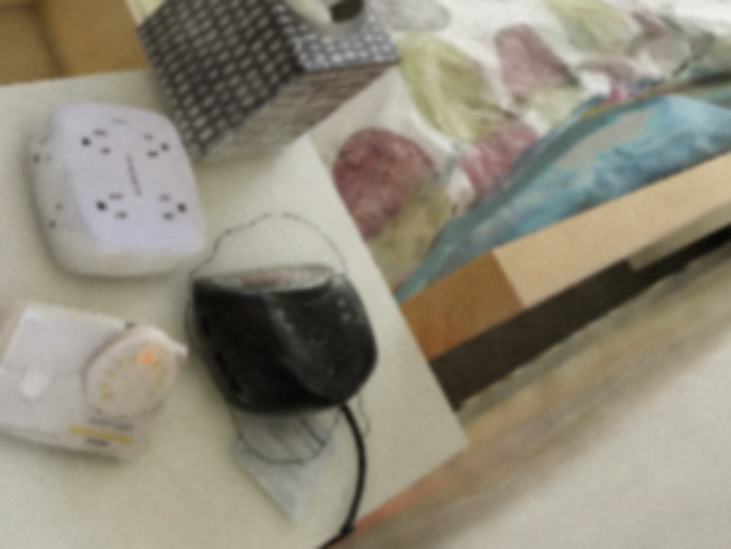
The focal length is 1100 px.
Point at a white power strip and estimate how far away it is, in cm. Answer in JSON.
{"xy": [116, 188], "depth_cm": 69.0}
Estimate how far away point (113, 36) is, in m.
0.97
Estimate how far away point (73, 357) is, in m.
0.59
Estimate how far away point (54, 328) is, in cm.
57.9
